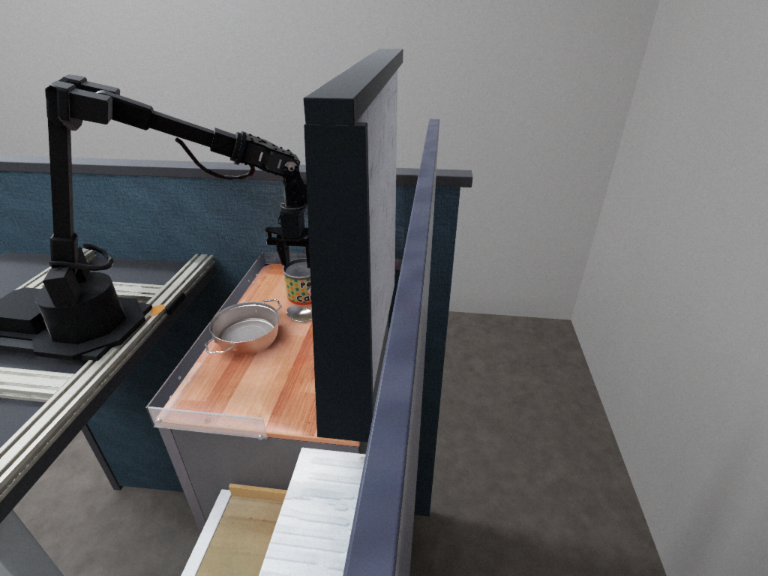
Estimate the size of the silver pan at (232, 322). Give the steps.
True span ≈ 10.6 cm
Opposite edges: (210, 332), (278, 324)
Apparent span = sqrt((278 - 210)^2 + (332 - 324)^2) = 68 px
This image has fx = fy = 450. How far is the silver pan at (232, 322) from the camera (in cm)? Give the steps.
Distance = focal length * true span / apparent span = 450 * 10.6 / 68 = 70.1 cm
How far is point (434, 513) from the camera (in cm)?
140.6
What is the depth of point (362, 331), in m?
0.47
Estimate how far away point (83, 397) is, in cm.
61.2
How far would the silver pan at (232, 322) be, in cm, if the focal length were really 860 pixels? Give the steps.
Distance = focal length * true span / apparent span = 860 * 10.6 / 68 = 134.1 cm
